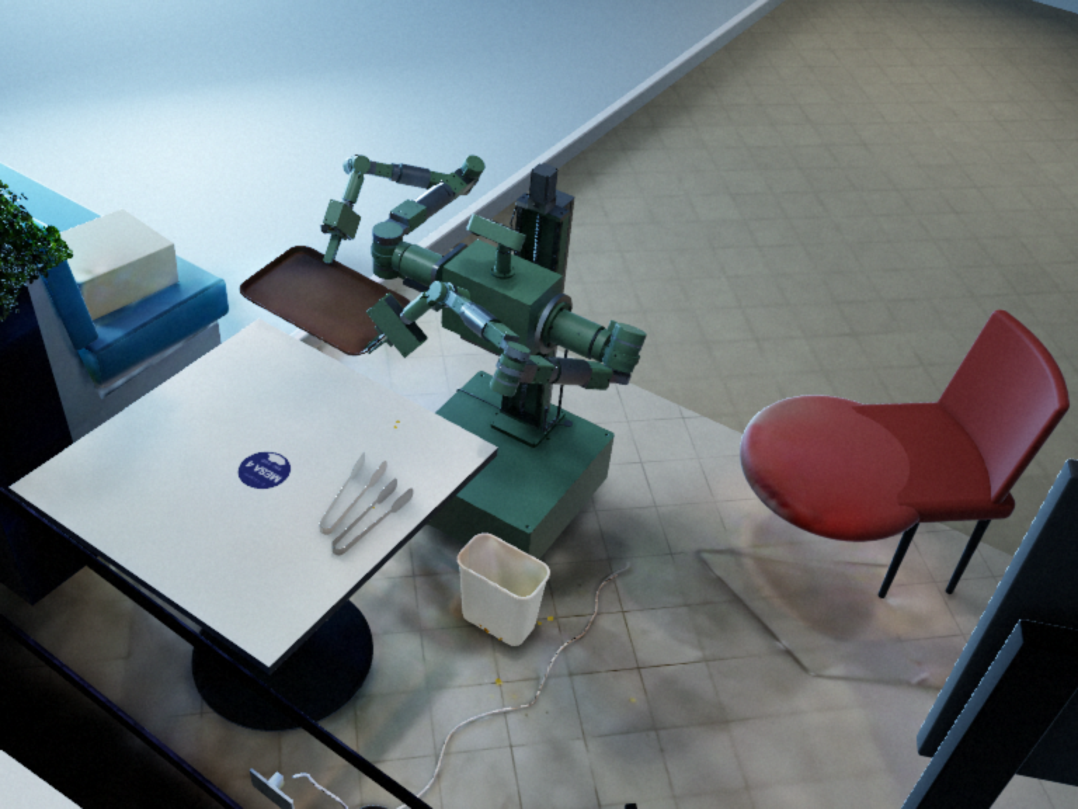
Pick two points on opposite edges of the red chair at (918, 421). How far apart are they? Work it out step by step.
Physical size ≈ 83.3 cm
Opposite edges: (827, 537), (1006, 311)
Size in pixels = √((1006 − 827)² + (537 − 311)²) = 288 px
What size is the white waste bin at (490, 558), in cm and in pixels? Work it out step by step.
Physical size ≈ 26.1 cm
Opposite edges: (459, 567), (538, 610)
Size in pixels = √((538 − 459)² + (610 − 567)²) = 90 px
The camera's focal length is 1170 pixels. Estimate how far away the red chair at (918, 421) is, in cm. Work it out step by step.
Distance = focal length × physical size / size in pixels = 1170 × 83.3 / 288 = 338.4 cm
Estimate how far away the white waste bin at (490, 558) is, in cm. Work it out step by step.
Distance = focal length × physical size / size in pixels = 1170 × 26.1 / 90 = 339.3 cm
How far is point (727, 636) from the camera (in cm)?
341.8
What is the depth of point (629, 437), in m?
4.007
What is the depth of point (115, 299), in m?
3.424
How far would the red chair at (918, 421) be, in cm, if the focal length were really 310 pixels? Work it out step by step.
Distance = focal length × physical size / size in pixels = 310 × 83.3 / 288 = 89.7 cm
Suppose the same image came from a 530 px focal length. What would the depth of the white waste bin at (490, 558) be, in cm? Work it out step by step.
Distance = focal length × physical size / size in pixels = 530 × 26.1 / 90 = 153.7 cm
